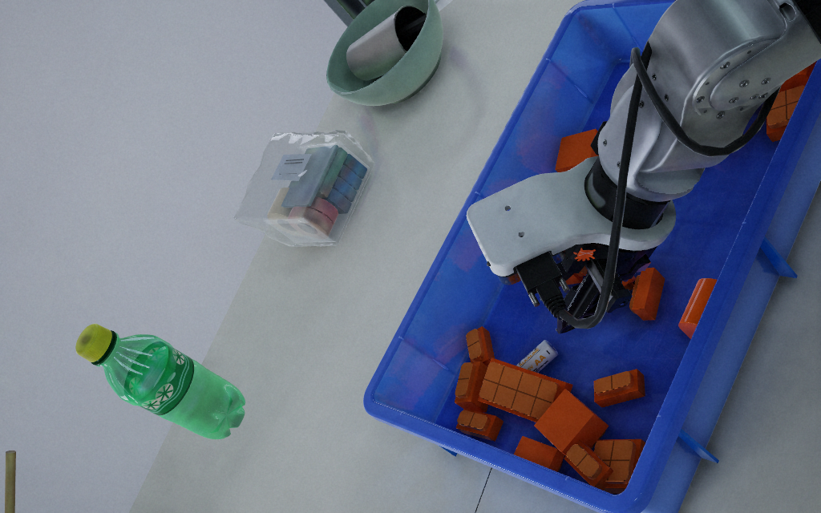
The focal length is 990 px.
Query: Looking at the green soda bottle at 153,386, how wide is it?
1: 0.031 metres
2: 0.103 metres
3: 0.057 metres
Result: 3
Query: Where along the depth axis is the green soda bottle at 153,386, counting from the camera?
1: 0.841 metres
2: 1.784 metres
3: 3.785 metres
4: 0.397 metres
Result: 1
